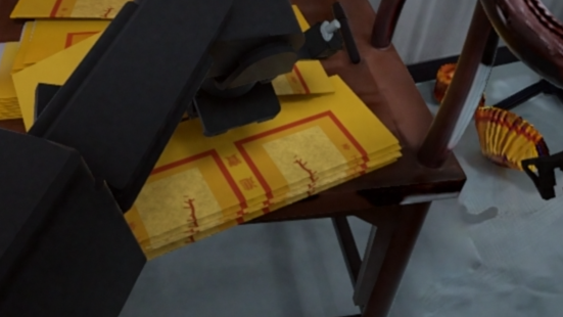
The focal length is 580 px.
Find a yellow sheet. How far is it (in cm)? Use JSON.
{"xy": [191, 239], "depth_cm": 51.0}
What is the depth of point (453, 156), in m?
0.613
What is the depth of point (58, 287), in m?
0.215
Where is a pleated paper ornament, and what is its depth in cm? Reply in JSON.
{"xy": [523, 141], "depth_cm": 112.4}
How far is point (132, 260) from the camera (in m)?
0.268
